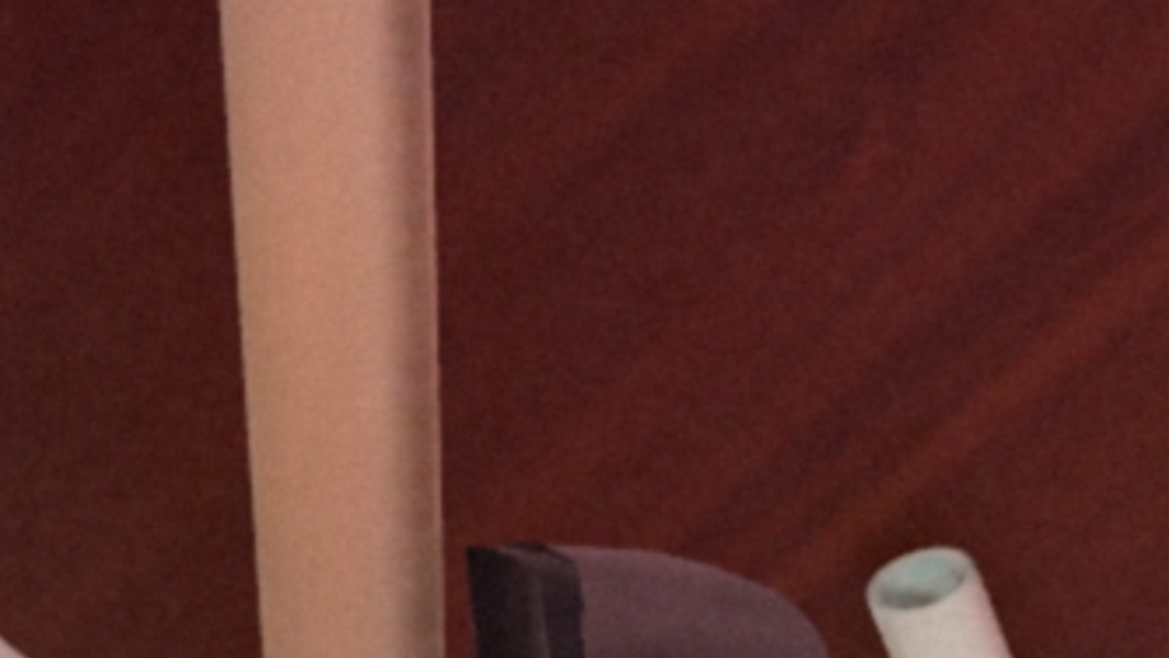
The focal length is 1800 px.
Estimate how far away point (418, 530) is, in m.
0.143
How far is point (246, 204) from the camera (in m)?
0.133
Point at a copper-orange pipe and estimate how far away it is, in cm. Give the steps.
Location: (330, 488)
Endpoints: (242, 305), (437, 301)
Span in pixels = sqrt((437 - 242)**2 + (305 - 301)**2) = 195 px
True span ~ 1.5 cm
Depth = focal length * true span / span in pixels = 1800 * 1.5 / 195 = 13.8 cm
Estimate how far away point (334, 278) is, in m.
0.132
